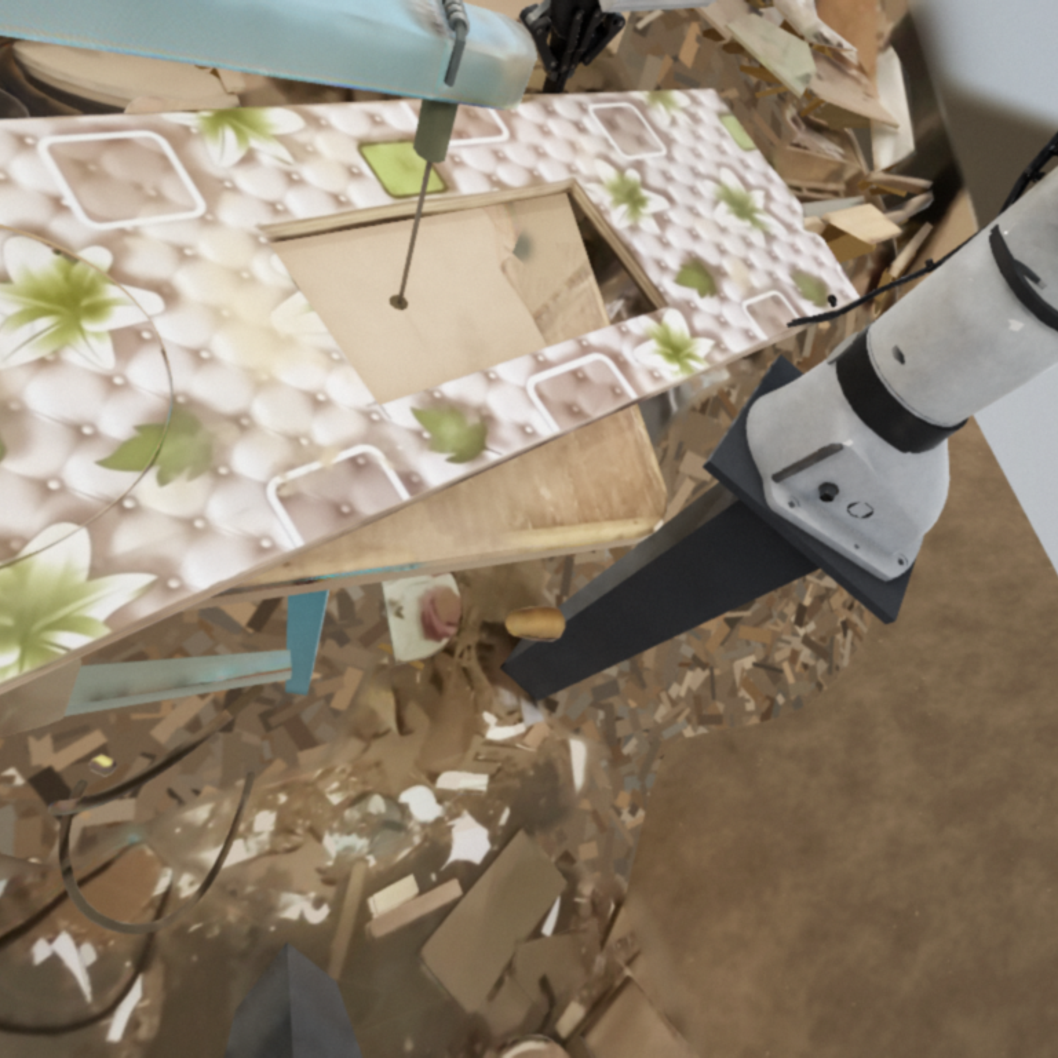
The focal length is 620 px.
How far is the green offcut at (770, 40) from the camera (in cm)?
136.3
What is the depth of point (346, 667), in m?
1.257
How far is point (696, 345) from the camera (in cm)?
63.2
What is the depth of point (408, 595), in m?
1.299
